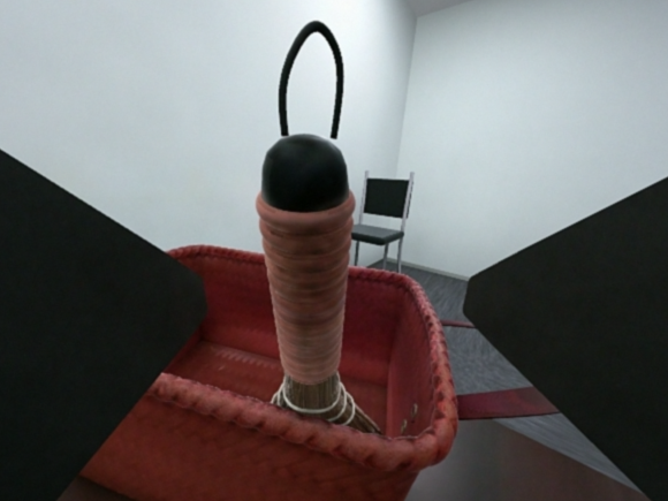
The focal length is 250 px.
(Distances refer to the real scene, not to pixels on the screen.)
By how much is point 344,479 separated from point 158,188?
1.283 m

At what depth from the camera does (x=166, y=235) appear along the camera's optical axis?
1139mm

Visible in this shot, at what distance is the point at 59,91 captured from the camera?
30.52 inches

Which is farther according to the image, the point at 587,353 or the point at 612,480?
the point at 612,480

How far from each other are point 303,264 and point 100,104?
4.187 ft

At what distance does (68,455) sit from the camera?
32 mm

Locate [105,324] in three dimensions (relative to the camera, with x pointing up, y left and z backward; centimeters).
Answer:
(-1.1, 3.6, -3.7)

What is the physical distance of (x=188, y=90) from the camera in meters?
1.091

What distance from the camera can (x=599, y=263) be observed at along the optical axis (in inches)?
1.62

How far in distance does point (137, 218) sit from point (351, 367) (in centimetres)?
112.5

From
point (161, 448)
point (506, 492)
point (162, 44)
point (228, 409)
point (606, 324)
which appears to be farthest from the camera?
point (162, 44)

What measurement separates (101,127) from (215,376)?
1.064 meters

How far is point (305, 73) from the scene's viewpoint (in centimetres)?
164.4

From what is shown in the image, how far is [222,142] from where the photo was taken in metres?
1.274

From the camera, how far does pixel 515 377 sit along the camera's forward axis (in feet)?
4.972

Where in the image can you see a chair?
[381,237]

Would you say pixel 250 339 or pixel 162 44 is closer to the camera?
pixel 250 339

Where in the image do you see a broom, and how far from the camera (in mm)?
(296, 166), 54 mm

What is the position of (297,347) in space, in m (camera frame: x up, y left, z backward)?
(-0.035, 0.014, -0.092)
